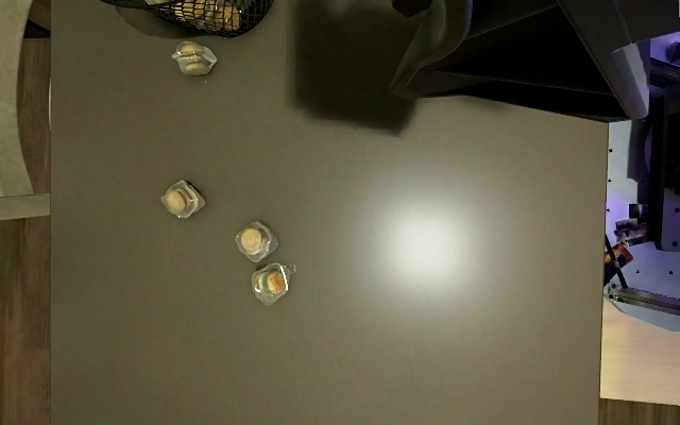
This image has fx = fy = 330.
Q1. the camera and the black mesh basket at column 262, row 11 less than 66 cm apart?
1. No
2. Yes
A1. 2

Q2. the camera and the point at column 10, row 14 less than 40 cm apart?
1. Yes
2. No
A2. 2

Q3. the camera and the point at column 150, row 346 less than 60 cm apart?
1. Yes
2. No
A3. 1

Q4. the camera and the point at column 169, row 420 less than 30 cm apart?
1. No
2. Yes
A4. 1

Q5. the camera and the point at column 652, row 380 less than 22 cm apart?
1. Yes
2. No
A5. 2

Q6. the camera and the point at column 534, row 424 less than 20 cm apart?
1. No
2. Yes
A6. 1

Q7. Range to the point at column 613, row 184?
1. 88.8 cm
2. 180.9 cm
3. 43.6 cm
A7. 3

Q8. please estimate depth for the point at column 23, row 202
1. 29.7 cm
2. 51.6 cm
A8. 2

